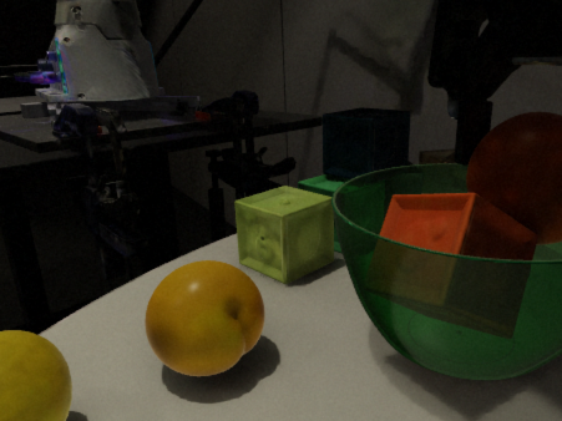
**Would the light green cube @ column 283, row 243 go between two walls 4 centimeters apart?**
No.

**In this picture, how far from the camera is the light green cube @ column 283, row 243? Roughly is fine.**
Roughly 32 centimeters from the viewpoint.

